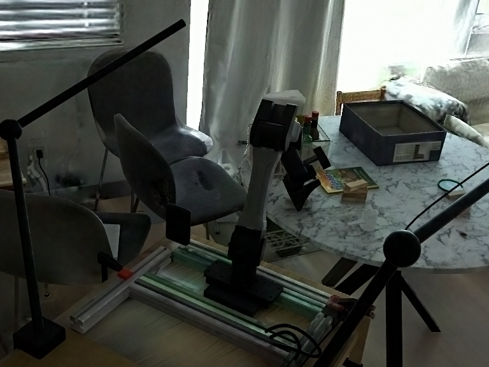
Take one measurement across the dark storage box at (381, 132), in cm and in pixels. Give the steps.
Real size ≈ 37.6 cm
Endpoints: (343, 135), (445, 129)
Size in the image = √((445 − 343)² + (135 − 129)²) = 102 px
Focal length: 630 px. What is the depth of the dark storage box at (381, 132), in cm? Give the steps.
Distance from the camera = focal length × real size / size in the image = 630 × 37.6 / 102 = 232.2 cm
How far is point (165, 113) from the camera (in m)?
3.060
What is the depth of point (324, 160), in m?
1.824
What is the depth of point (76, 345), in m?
1.387
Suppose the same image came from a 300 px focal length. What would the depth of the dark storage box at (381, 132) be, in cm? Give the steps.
Distance from the camera = focal length × real size / size in the image = 300 × 37.6 / 102 = 110.6 cm
